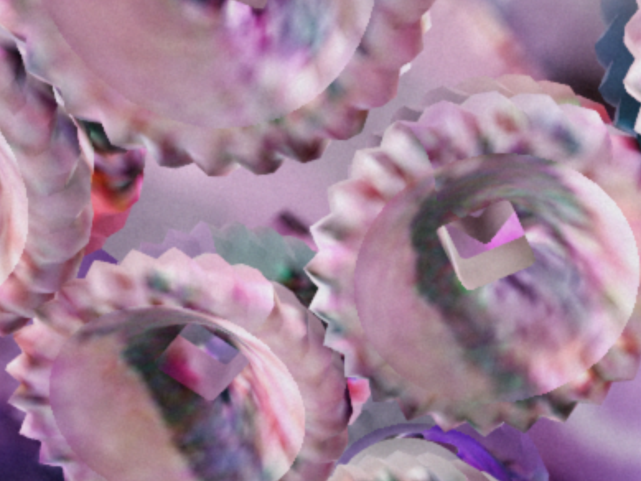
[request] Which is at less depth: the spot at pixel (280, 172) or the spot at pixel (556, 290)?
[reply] spot at pixel (556, 290)
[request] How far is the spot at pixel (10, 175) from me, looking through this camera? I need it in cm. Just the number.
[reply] 11.8
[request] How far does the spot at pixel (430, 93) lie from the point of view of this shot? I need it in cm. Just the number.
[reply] 12.6
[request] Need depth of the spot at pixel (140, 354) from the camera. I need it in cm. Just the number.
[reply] 14.2
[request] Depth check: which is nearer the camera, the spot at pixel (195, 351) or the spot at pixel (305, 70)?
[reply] spot at pixel (305, 70)
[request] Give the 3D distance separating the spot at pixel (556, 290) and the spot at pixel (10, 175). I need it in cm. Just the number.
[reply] 9.2
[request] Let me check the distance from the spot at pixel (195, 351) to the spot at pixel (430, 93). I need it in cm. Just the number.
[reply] 7.6
